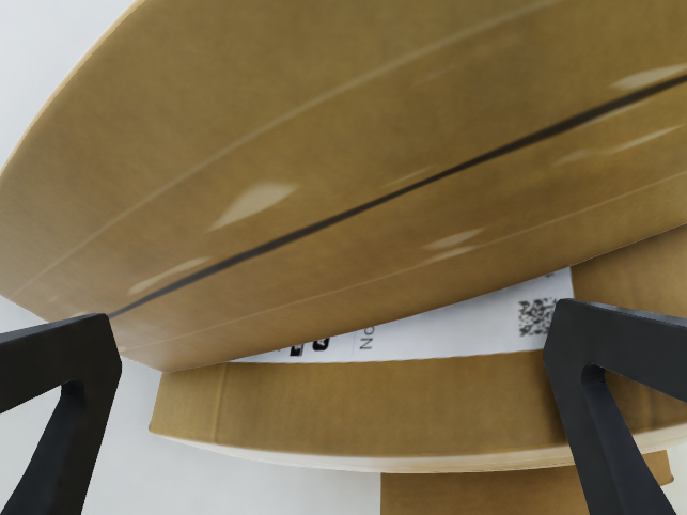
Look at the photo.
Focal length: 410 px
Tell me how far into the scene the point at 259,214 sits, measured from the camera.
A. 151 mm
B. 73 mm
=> B
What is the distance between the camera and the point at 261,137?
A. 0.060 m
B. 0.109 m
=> A
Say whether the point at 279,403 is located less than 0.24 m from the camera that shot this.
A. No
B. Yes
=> B
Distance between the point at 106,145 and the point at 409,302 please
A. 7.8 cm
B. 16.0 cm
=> A
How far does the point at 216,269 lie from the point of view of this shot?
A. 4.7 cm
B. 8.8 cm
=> B
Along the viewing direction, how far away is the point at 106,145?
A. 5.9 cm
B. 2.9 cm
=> A
